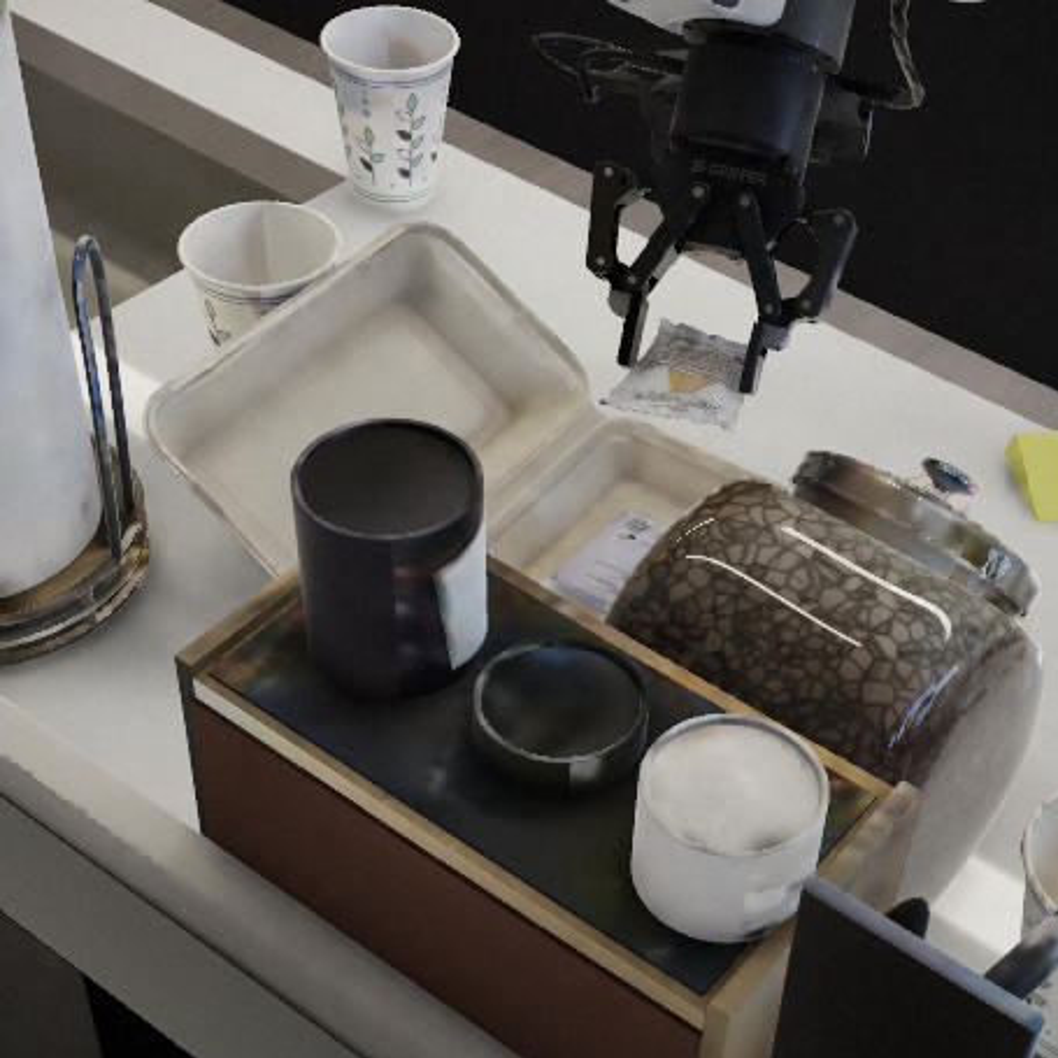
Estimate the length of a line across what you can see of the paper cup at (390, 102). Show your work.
Real size ~ 13.6 cm
Edges: (390, 7), (390, 211)
Size in pixels = 211 - 7 = 204 px
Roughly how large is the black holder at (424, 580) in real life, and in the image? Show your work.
Real size ~ 10.5 cm
Edges: (388, 418), (388, 699)
Size in pixels = 699 - 418 = 281 px
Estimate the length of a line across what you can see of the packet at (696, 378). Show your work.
Real size ~ 6.4 cm
Edges: (637, 361), (746, 394)
Size in pixels = sqrt((746 - 637)**2 + (394 - 361)**2) = 114 px
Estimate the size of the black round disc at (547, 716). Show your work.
Real size ~ 6.4 cm
Edges: (472, 716), (648, 716)
Size in pixels = 648 - 472 = 176 px
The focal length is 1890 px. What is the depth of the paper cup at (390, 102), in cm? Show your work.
Distance = focal length * real size / size in pixels = 1890 * 13.6 / 204 = 126.0 cm
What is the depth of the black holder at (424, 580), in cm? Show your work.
Distance = focal length * real size / size in pixels = 1890 * 10.5 / 281 = 70.6 cm
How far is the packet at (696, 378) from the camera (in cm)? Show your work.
Distance = focal length * real size / size in pixels = 1890 * 6.4 / 114 = 106.1 cm
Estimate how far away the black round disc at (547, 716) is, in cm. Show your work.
Distance = focal length * real size / size in pixels = 1890 * 6.4 / 176 = 68.7 cm
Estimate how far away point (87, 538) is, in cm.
97.8
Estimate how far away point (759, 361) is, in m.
1.00
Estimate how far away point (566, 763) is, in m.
0.67
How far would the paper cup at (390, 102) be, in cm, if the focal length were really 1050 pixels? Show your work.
Distance = focal length * real size / size in pixels = 1050 * 13.6 / 204 = 70.0 cm
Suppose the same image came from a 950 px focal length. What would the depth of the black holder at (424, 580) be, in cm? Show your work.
Distance = focal length * real size / size in pixels = 950 * 10.5 / 281 = 35.5 cm
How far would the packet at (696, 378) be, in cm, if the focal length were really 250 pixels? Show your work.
Distance = focal length * real size / size in pixels = 250 * 6.4 / 114 = 14.0 cm
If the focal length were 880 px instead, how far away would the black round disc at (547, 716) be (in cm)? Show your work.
Distance = focal length * real size / size in pixels = 880 * 6.4 / 176 = 32.0 cm
